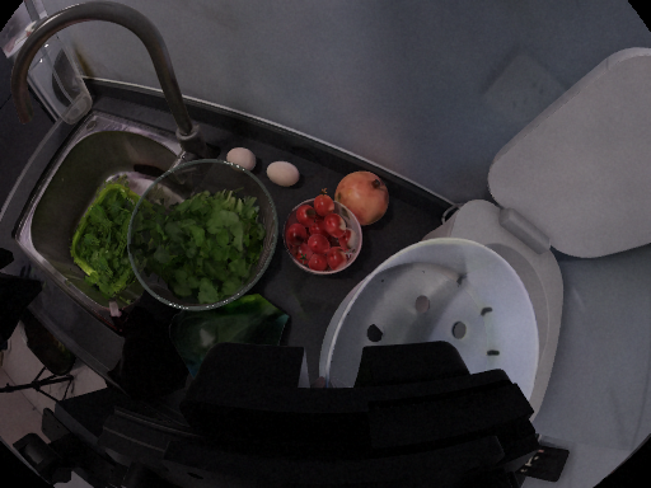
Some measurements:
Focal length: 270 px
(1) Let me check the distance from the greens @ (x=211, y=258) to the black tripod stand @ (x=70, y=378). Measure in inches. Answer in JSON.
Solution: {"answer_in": 56.5}
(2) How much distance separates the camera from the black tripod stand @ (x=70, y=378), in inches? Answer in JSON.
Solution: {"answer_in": 31.6}
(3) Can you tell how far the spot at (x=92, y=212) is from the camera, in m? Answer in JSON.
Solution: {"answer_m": 0.459}
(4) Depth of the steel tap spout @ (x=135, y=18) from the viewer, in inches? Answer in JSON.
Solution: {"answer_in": 6.1}
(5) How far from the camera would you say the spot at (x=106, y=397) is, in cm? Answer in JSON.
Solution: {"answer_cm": 39.9}
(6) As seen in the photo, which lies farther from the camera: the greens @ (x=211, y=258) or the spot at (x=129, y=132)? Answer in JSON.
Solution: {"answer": "spot at (x=129, y=132)"}
